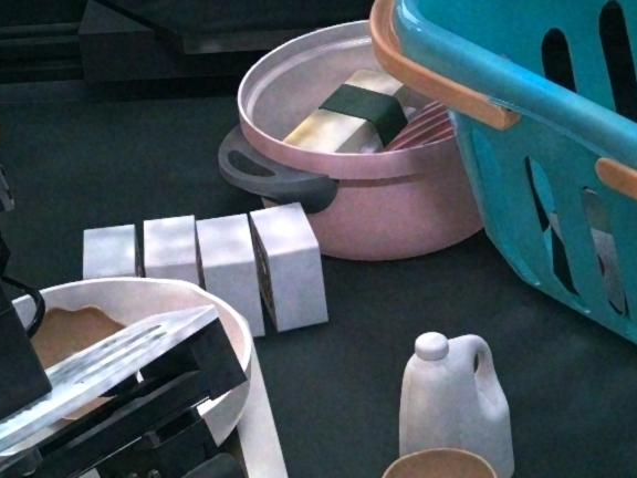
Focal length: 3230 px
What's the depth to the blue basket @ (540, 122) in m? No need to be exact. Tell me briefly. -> Around 1.2 metres.
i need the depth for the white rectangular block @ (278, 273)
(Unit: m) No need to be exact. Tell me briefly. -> About 1.3 metres from the camera.
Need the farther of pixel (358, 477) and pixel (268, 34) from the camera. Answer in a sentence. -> My answer is pixel (268, 34).
